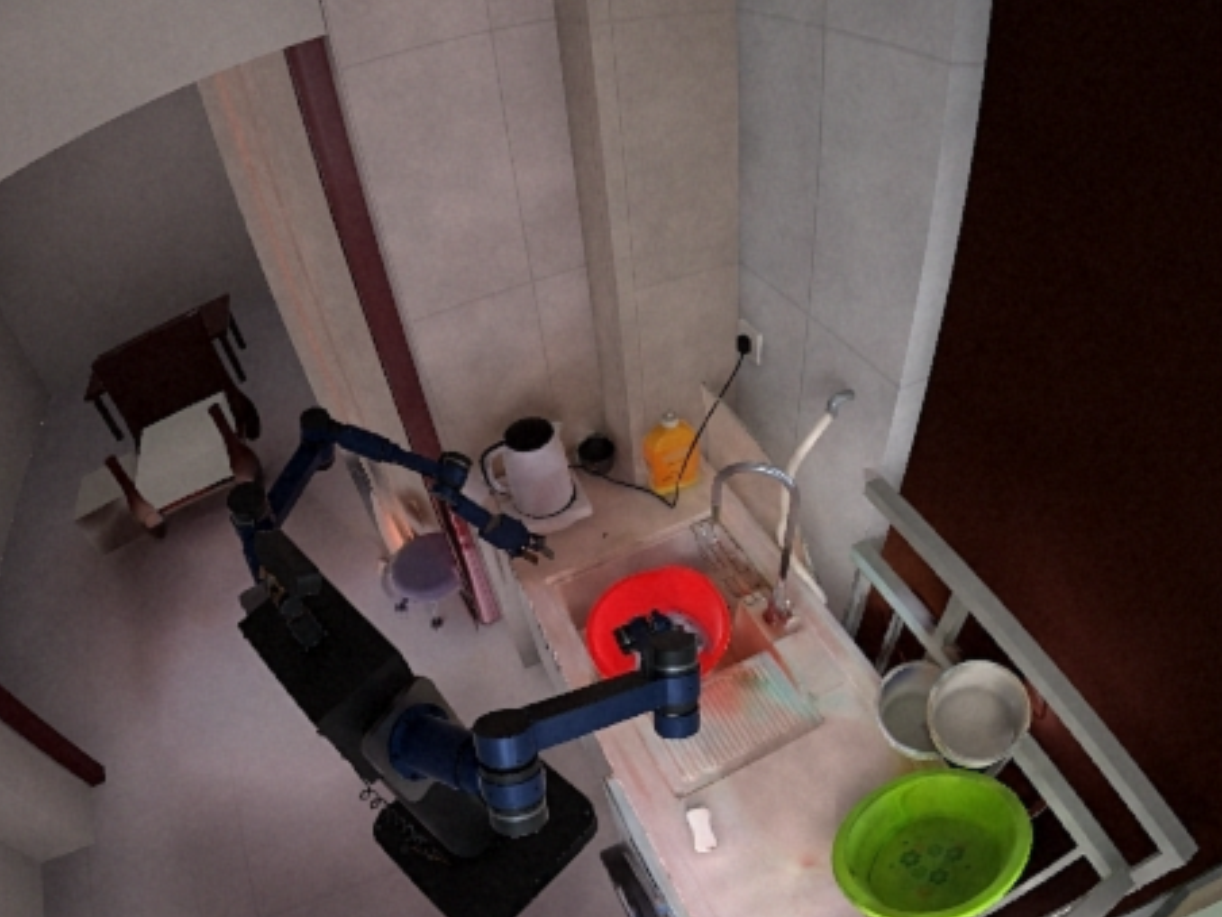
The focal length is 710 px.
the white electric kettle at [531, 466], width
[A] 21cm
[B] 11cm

[A] 21cm

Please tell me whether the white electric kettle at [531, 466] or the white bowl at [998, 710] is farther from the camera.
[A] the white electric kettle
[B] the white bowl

[A] the white electric kettle

